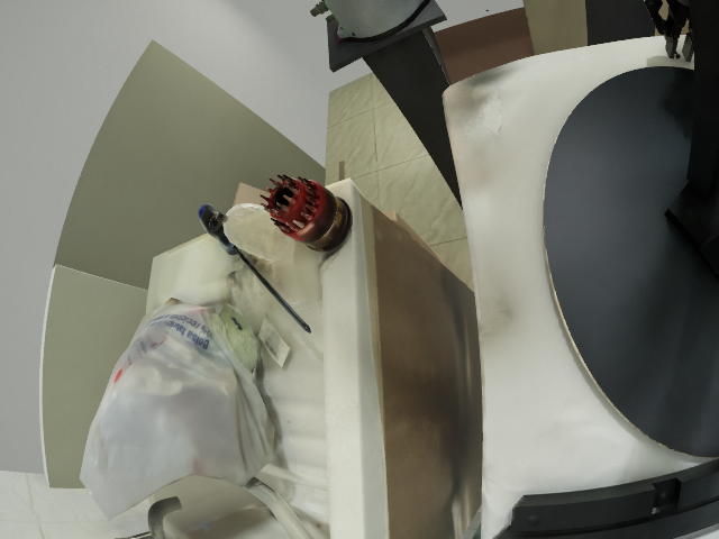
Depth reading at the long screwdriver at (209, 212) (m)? 0.389 meters
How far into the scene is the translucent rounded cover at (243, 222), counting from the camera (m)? 0.289 meters
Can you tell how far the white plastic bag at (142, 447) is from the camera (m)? 0.208 meters
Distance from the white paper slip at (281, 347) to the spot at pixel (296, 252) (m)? 0.119 meters
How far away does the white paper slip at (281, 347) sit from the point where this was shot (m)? 0.367 meters
